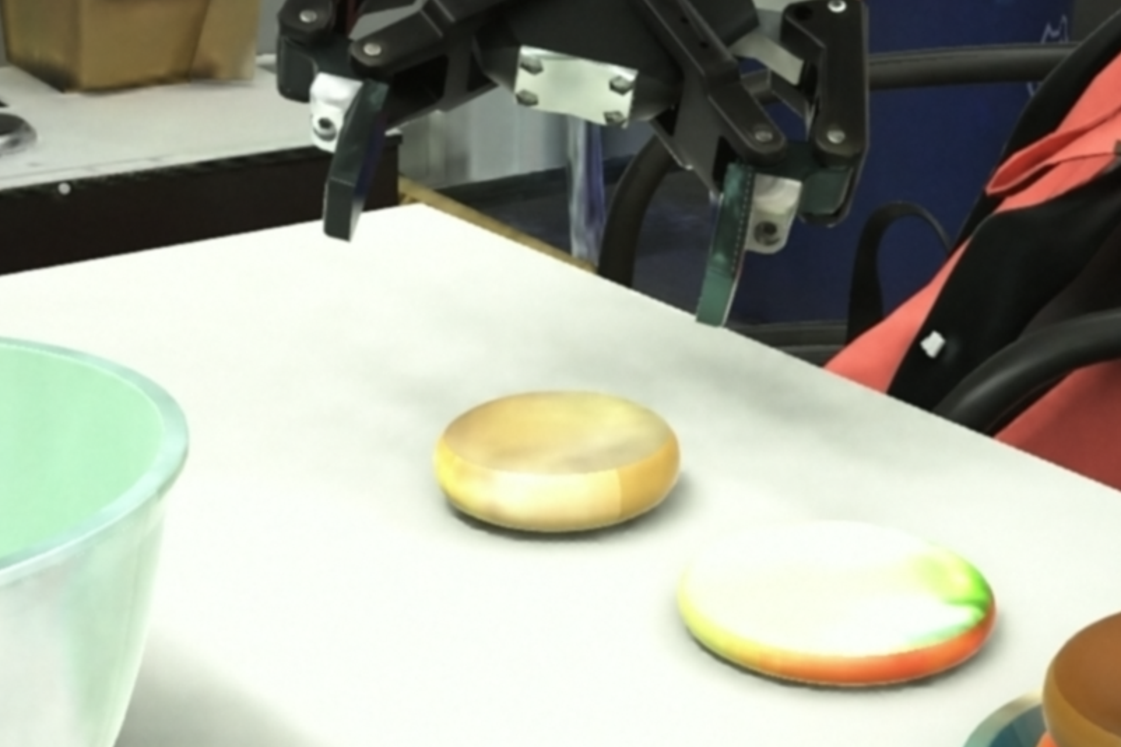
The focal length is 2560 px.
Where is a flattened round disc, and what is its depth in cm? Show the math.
Pixel: (816, 589)
Opposite edges: (679, 603), (995, 603)
Apparent span = 995 - 679 = 316 px
True span ≈ 6.9 cm
Depth = focal length × true span / apparent span = 2560 × 6.9 / 316 = 55.9 cm
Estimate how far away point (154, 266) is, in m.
0.850
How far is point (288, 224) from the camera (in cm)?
246.6
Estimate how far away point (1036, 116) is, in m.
1.509
